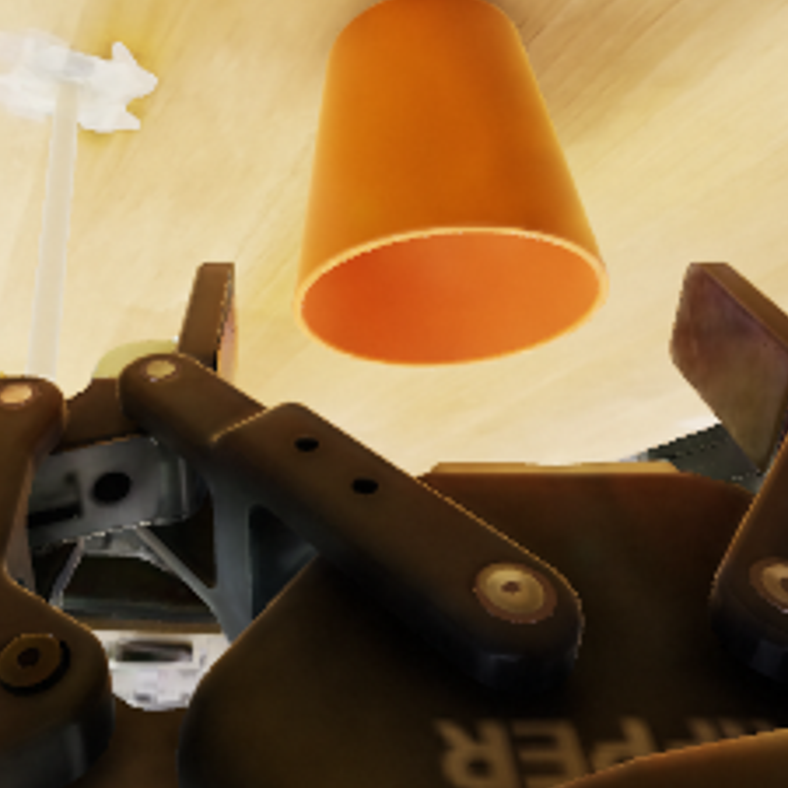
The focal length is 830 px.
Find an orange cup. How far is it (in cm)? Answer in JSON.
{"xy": [411, 141], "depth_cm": 19.0}
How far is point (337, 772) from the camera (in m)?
0.065
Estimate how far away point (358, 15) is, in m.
0.228
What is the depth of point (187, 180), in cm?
30.2
